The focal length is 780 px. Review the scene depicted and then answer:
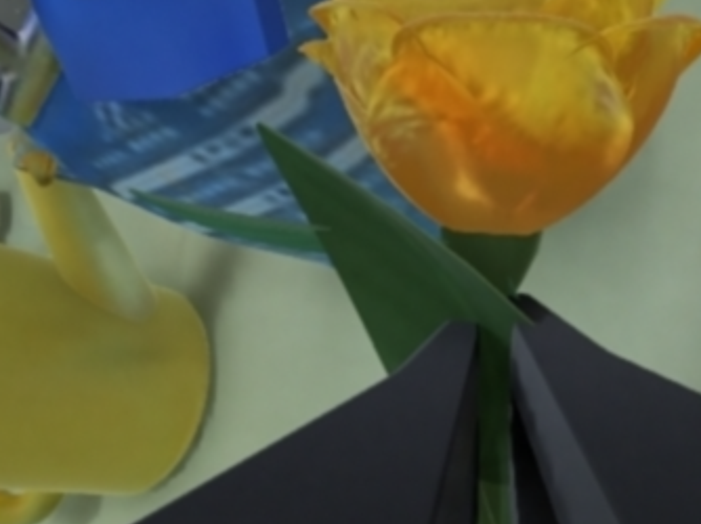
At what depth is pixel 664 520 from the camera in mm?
36

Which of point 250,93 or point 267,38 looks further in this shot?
point 250,93

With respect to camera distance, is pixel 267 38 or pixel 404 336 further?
pixel 267 38

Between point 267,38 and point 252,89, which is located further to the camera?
point 252,89

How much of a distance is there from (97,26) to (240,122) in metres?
0.045

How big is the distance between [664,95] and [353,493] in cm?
6.6

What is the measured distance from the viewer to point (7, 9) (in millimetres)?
200

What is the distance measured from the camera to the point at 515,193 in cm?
8.6

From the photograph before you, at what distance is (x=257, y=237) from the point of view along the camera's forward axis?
4.18 inches

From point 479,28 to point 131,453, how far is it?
0.298 metres

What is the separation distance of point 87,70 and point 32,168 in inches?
3.03

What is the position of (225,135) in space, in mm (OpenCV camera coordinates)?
(-31, -33, 208)

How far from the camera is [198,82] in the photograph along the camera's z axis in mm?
155

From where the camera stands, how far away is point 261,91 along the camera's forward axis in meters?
0.193

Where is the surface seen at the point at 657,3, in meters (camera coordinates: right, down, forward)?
(0.041, -0.035, 0.099)

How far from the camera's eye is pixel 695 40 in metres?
0.092

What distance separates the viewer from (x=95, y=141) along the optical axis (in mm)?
223
